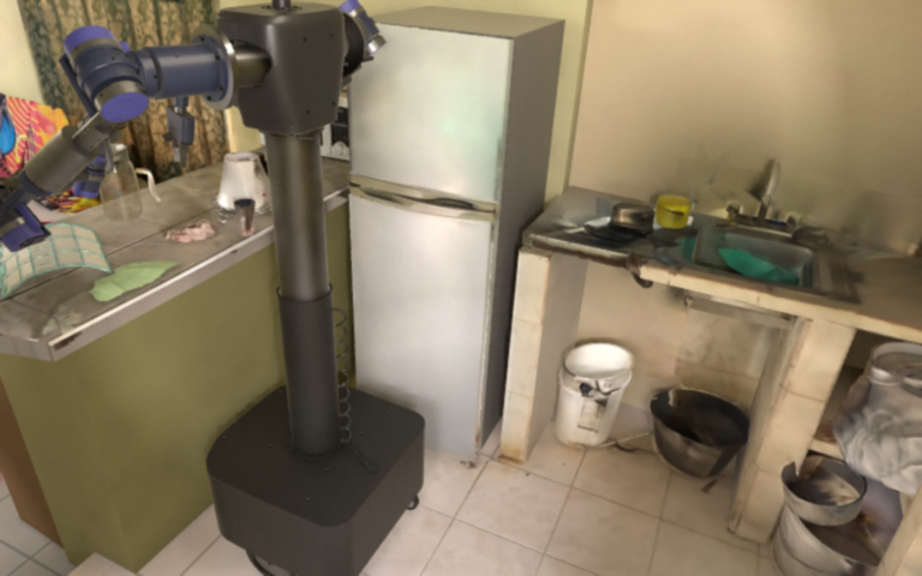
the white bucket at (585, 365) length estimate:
0.46 m
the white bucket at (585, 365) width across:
0.27 m
